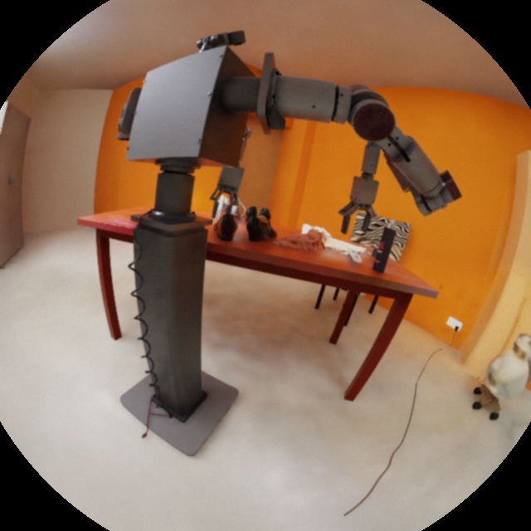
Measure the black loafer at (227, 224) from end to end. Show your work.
Physical span ~ 9.6 cm
Edges: (219, 238), (234, 215)
Apparent span = sqrt((234 - 219)**2 + (238 - 215)**2) = 27 px
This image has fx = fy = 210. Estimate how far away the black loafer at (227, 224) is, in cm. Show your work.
Depth = focal length * physical span / apparent span = 210 * 9.6 / 27 = 74.7 cm
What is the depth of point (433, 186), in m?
0.371
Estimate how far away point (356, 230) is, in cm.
207.5
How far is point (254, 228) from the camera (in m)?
0.773
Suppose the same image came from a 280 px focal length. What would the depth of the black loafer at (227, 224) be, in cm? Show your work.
Depth = focal length * physical span / apparent span = 280 * 9.6 / 27 = 99.6 cm
